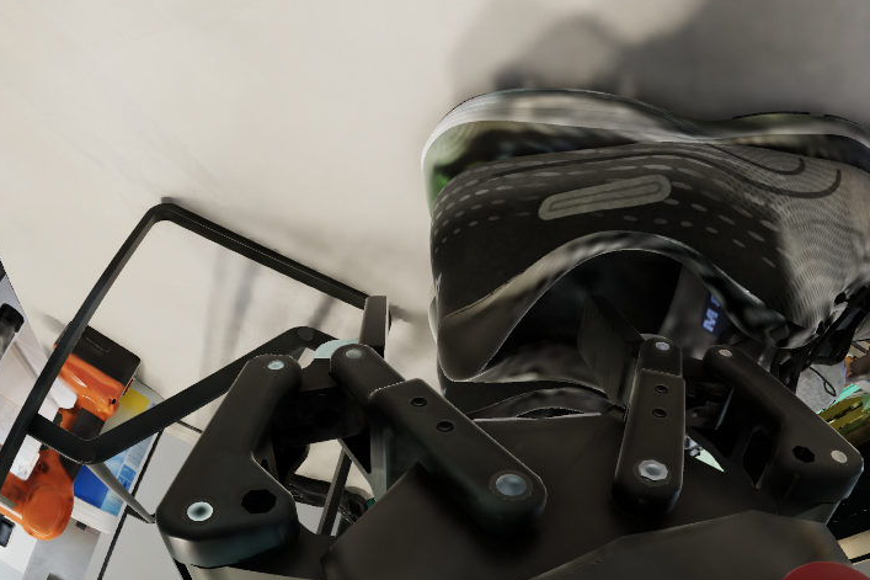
Looking through the wrist camera, the vertical separation between the gripper's forward line and the black wire rack at (207, 392) is 78 millimeters down.
The range from the camera to the black wire rack at (207, 392) is 257 millimeters.
To line up on point (265, 70), the camera view shows the gripper should go up.
The along-axis distance from the fingertips to point (265, 70) works out to 77 millimeters.
Measured left/right from the fingertips, the black wire rack at (207, 392) sits 137 millimeters left.
